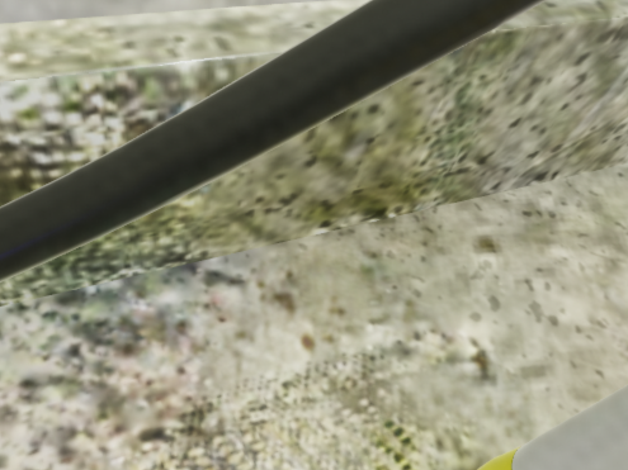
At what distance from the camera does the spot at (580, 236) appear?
23.7 cm
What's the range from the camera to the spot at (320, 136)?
16.8 cm
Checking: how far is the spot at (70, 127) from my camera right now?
12.7 cm
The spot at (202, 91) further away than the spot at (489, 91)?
no
